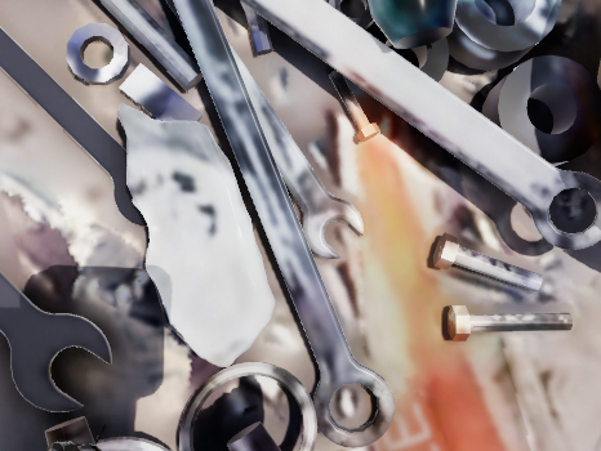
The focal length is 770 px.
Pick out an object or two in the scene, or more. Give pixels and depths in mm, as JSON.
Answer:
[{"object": "dark grey open-ended spanner", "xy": [39, 331], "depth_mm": 247}, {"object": "thick metal ring", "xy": [569, 80], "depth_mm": 240}, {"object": "long flat spanner", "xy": [424, 103], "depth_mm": 239}]

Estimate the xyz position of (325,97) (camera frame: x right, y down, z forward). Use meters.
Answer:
(0.009, -0.044, 0.261)

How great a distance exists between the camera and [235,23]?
26.2 centimetres

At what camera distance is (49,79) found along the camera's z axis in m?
0.255

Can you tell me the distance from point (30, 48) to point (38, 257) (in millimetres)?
70

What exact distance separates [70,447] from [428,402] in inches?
7.28

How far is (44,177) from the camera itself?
0.847 feet

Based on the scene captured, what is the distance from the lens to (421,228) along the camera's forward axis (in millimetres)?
259

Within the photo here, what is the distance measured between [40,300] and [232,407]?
0.072 metres

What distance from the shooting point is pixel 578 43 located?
26.4 centimetres

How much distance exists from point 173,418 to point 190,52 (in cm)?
12.2

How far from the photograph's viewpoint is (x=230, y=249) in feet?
0.787

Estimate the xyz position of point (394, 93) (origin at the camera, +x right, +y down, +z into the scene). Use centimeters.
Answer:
(3.0, -4.2, 24.1)

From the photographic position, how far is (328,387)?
249 millimetres

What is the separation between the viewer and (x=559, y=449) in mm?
257

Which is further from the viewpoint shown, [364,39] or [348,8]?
[348,8]
